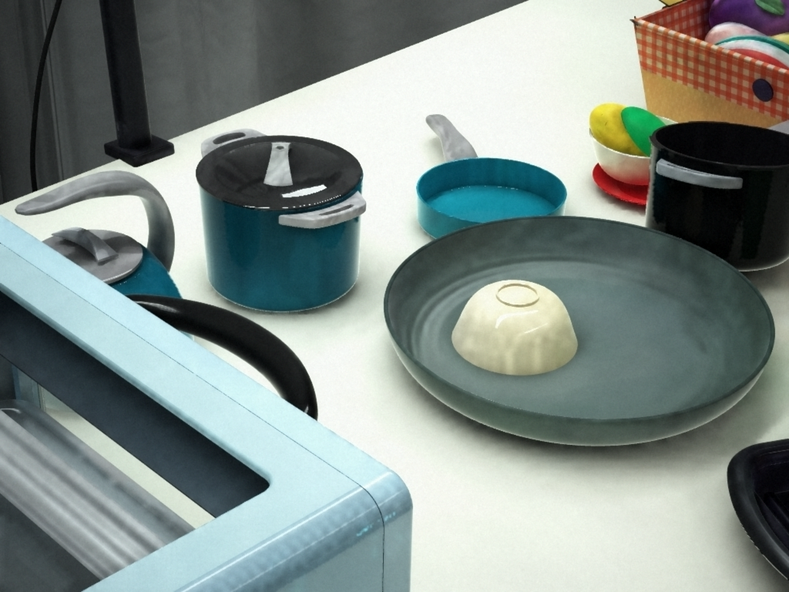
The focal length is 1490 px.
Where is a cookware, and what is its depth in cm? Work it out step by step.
Position in the image: (236, 181)
Edges: (195, 172), (361, 172)
Size in pixels = 361 - 195 = 166 px
Real size ~ 11.2 cm
Distance from the camera = focal length * real size / size in pixels = 1490 * 11.2 / 166 = 100.5 cm
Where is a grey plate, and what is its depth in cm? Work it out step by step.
Position in the image: (634, 321)
Edges: (387, 330), (774, 330)
Size in pixels = 774 - 387 = 387 px
Real size ~ 24.8 cm
Distance from the camera = focal length * real size / size in pixels = 1490 * 24.8 / 387 = 95.5 cm
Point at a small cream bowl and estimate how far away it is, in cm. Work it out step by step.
Position in the image: (490, 340)
Edges: (454, 327), (572, 327)
Size in pixels = 572 - 454 = 118 px
Real size ~ 7.6 cm
Distance from the camera = focal length * real size / size in pixels = 1490 * 7.6 / 118 = 96.0 cm
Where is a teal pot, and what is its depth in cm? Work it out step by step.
Position in the image: (235, 241)
Edges: (205, 253), (360, 236)
Size in pixels = sqrt((360 - 205)**2 + (253 - 236)**2) = 156 px
Real size ~ 10.6 cm
Distance from the camera = focal length * real size / size in pixels = 1490 * 10.6 / 156 = 101.2 cm
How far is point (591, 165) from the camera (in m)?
1.222
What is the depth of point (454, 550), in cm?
80.6
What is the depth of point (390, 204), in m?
1.155
